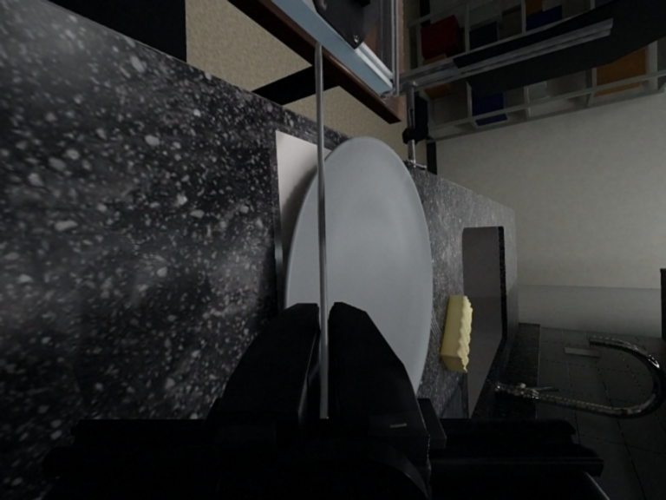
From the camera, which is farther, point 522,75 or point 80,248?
point 522,75

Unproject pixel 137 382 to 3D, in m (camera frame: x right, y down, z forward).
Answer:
(-0.079, 0.053, 0.128)

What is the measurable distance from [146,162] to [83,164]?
0.02m

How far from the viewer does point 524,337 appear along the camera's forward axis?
1.51 meters

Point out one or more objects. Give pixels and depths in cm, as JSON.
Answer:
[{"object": "yellow sponge", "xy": [459, 338], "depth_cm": 47.6}, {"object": "silver utensil", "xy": [321, 239], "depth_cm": 7.9}]

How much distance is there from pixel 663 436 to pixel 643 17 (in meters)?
1.00

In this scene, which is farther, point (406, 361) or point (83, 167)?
point (406, 361)

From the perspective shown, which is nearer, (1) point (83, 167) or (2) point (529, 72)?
(1) point (83, 167)

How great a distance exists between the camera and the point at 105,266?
119mm

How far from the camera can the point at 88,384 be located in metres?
0.11

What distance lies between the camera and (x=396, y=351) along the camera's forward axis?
32.3cm

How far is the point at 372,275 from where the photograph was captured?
286 mm

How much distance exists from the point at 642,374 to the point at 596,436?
0.52 meters

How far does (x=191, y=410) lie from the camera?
0.15 meters

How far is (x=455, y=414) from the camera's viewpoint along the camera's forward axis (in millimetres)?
535

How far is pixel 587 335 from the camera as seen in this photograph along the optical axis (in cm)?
152.3

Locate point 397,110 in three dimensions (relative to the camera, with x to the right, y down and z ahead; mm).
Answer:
(88, -190, 431)

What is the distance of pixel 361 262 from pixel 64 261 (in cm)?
19.8
